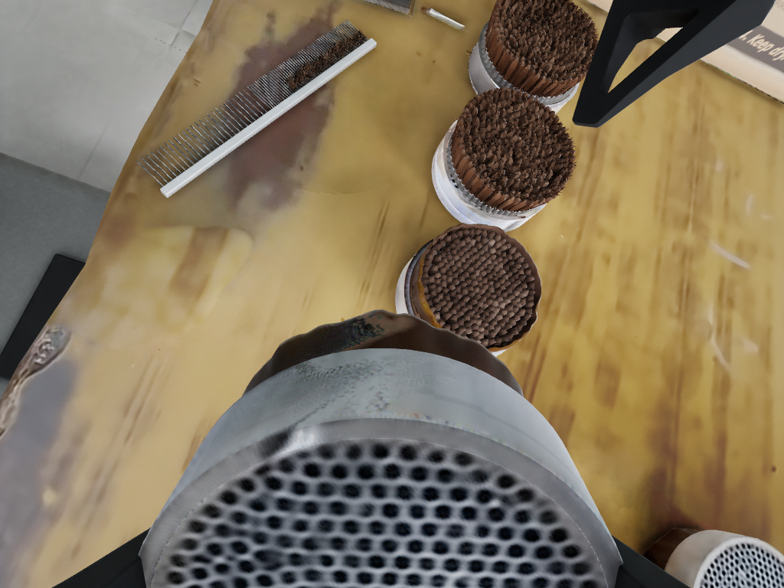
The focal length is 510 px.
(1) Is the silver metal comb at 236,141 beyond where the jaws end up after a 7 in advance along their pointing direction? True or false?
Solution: true
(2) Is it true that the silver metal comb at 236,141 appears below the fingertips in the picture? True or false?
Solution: false
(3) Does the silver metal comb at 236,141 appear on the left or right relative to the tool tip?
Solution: left
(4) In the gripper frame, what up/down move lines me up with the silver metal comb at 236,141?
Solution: 3.0 in up
